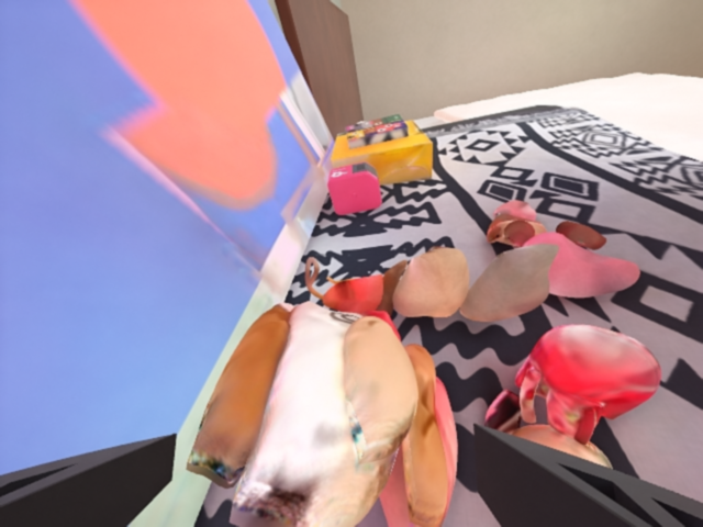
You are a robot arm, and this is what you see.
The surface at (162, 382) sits 5.5 inches from the camera.
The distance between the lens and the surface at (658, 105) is 39.9 inches.
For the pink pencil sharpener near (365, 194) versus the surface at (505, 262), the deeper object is the pink pencil sharpener near (365, 194).
